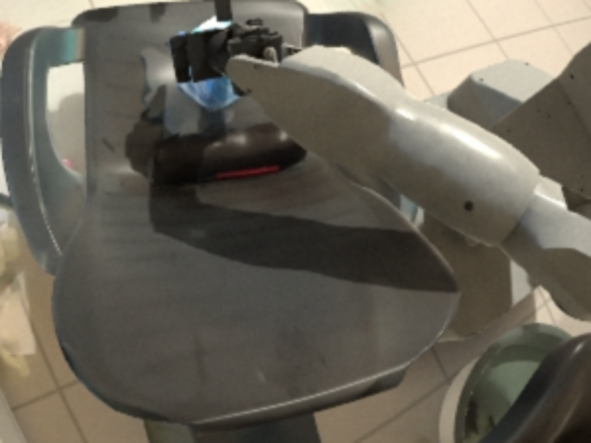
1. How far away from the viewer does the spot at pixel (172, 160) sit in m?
About 0.675 meters.
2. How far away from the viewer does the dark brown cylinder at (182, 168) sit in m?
About 0.679 meters.
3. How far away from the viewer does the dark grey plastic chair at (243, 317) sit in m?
About 0.454 meters.
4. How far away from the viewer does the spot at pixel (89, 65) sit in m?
About 0.682 meters.
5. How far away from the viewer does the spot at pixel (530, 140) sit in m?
About 0.674 meters.
